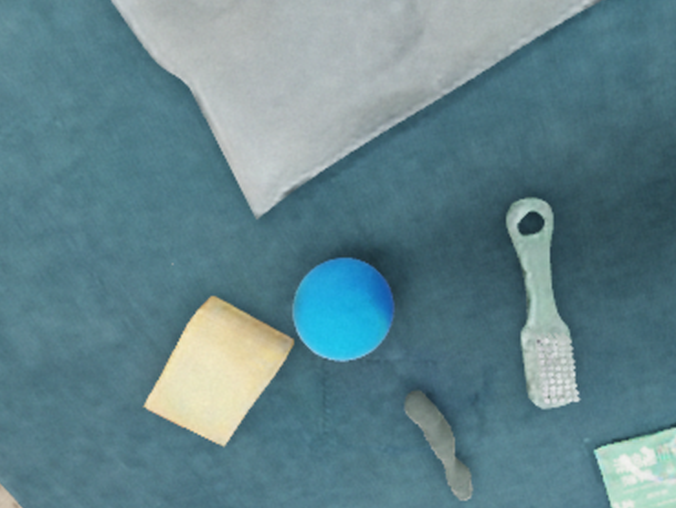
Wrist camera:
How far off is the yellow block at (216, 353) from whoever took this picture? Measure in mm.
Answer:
265 millimetres or so.
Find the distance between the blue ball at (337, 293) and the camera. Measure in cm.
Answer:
20.4 centimetres from the camera.
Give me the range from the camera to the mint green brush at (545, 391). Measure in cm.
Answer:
It's roughly 24.7 centimetres from the lens.
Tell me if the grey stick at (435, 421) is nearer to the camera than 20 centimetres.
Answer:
no
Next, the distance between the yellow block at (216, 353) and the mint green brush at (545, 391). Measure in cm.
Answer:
Roughly 23.7 centimetres.
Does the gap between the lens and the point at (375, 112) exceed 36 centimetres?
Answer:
no
